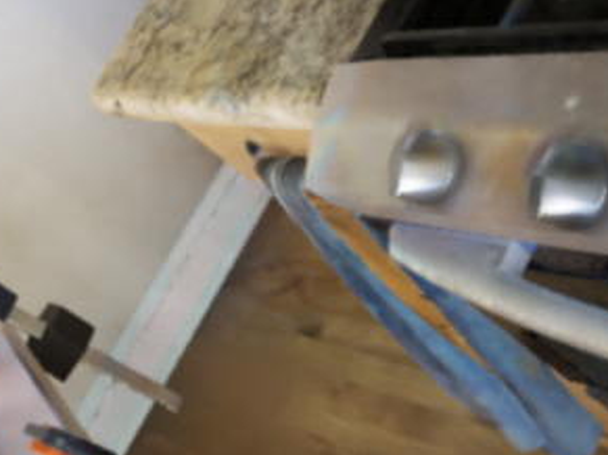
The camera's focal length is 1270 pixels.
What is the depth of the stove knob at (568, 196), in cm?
67.8
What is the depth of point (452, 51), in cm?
88.5
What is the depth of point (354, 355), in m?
2.215
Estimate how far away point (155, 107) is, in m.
1.168
